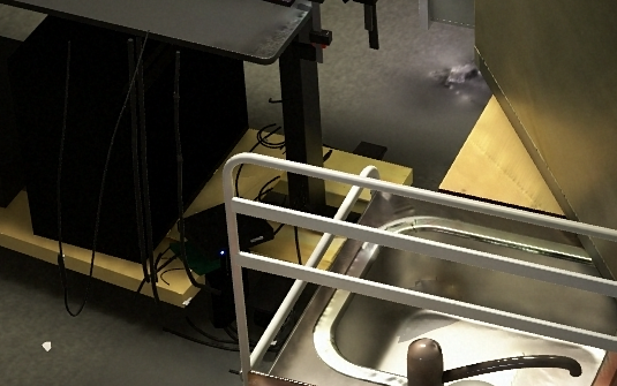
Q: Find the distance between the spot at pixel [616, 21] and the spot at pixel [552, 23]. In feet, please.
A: 1.0
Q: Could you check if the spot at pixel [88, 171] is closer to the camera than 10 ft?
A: No
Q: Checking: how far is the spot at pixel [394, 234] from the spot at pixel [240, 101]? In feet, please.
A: 6.9
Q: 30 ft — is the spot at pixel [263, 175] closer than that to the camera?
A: Yes
